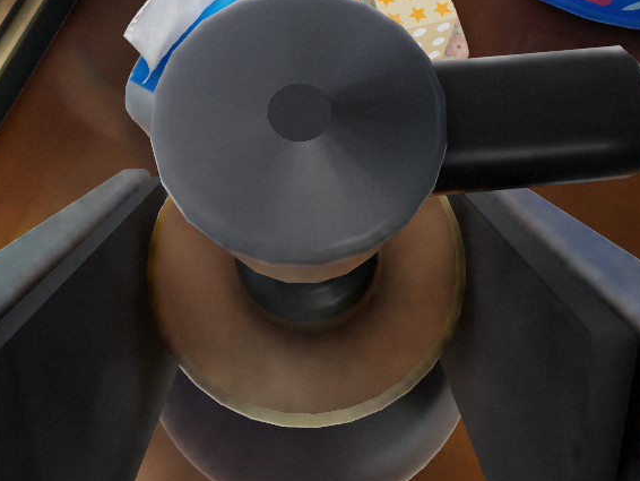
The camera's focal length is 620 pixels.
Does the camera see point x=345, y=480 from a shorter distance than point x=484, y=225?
nope
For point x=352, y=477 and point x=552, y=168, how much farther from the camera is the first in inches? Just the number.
2.8
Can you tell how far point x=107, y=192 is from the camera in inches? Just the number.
3.0
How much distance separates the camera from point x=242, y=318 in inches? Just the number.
2.8
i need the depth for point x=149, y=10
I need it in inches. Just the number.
15.3
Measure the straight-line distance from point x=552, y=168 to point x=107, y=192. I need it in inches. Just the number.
2.1
